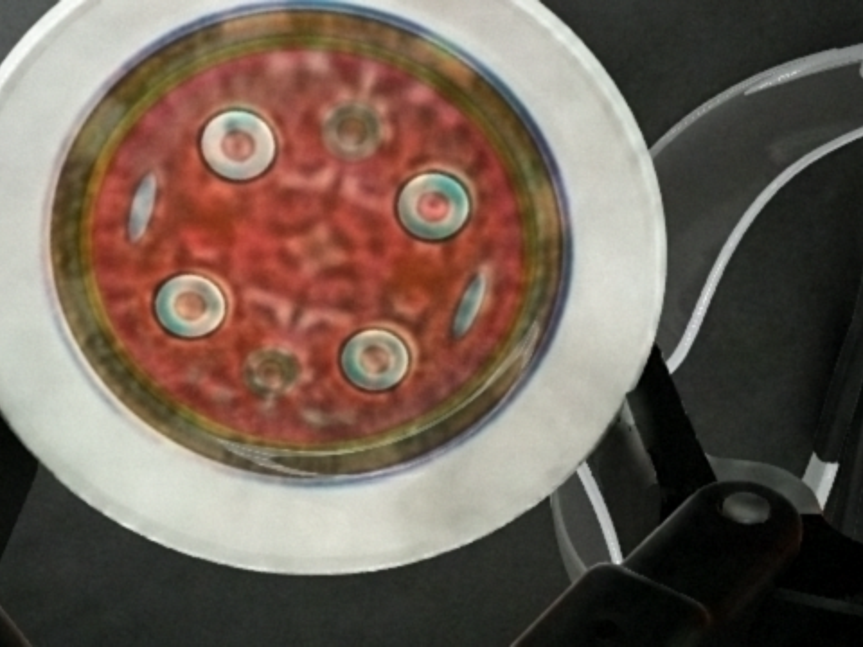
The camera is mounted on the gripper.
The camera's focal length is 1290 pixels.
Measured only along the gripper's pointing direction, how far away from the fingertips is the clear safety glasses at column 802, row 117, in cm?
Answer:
4.2
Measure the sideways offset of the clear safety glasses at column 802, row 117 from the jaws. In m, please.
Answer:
right by 0.080
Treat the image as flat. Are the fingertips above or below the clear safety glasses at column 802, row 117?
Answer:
below
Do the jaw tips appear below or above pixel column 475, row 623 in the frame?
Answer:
above
